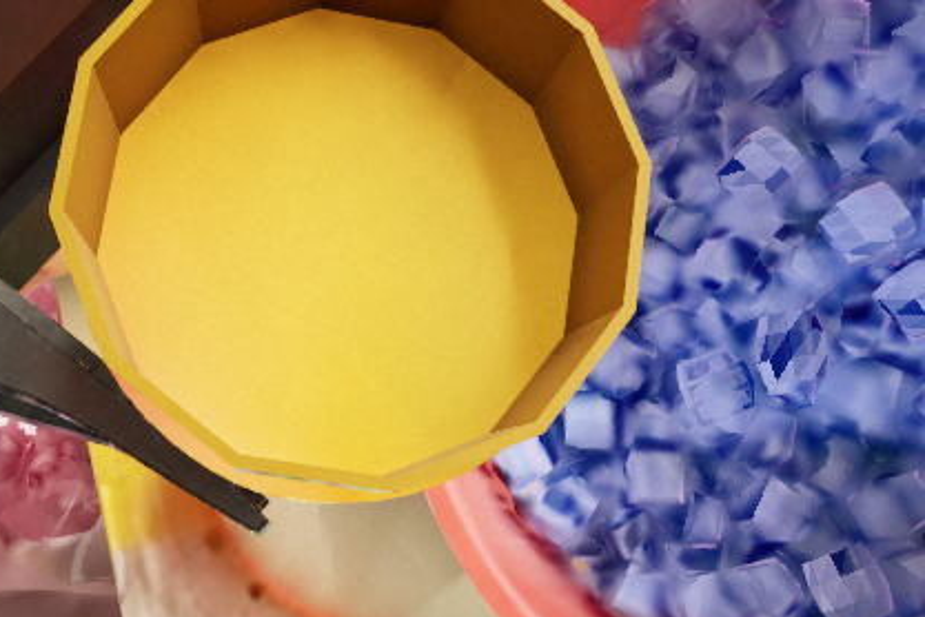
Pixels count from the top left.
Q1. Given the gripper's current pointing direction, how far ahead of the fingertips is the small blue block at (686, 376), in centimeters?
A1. 15.8cm

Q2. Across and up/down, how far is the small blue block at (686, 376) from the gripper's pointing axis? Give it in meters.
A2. right by 0.081m, down by 0.060m

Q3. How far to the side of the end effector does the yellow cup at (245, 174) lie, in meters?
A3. left by 0.018m

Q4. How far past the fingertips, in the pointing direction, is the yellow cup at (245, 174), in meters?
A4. 0.049m

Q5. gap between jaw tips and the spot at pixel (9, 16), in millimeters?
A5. 104mm

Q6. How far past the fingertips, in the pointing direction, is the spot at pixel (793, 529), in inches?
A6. 5.2in

